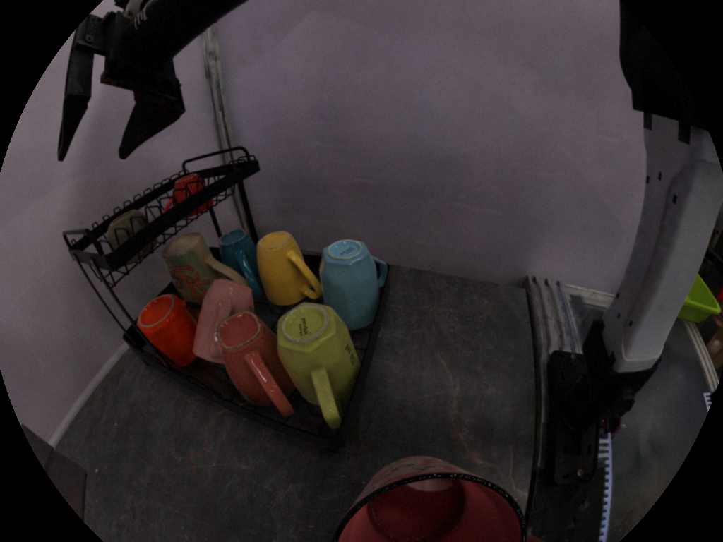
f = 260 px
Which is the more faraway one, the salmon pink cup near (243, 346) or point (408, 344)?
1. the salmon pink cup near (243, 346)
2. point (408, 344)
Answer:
2
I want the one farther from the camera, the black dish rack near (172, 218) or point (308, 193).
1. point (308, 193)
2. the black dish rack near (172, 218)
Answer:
1
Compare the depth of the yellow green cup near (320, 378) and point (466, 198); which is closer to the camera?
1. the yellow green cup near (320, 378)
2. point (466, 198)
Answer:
1
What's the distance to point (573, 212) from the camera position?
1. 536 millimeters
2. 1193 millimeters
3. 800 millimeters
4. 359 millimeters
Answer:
4
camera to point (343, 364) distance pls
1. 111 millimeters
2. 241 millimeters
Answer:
2
